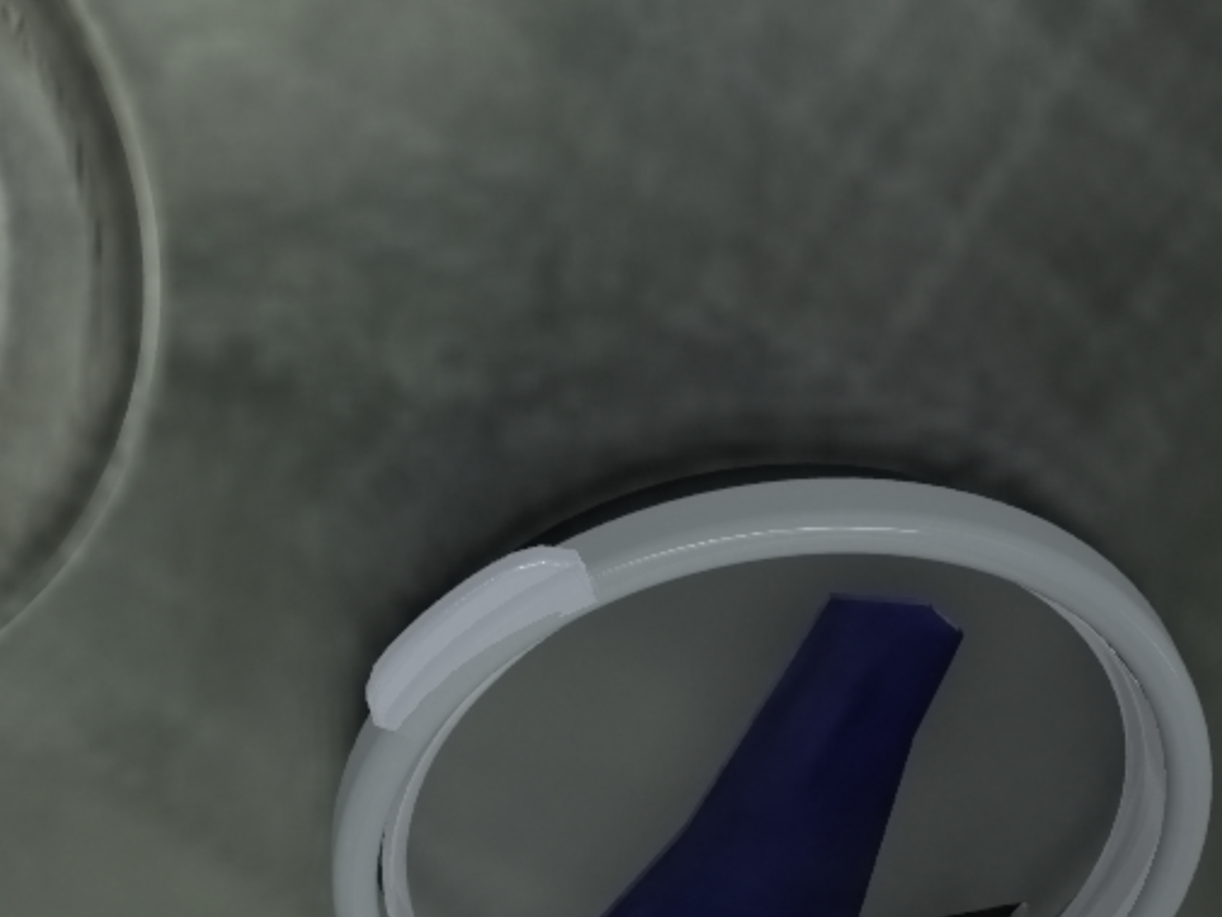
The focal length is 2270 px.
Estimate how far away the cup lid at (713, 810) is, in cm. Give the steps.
Real span: about 8.8 cm
Edges: (333, 810), (1209, 810)
Span in the image = 1209 - 333 = 876 px
Depth = focal length * real span / span in the image = 2270 * 8.8 / 876 = 22.8 cm
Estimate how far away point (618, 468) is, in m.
0.219
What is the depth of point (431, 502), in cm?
22.1
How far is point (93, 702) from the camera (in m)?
0.234
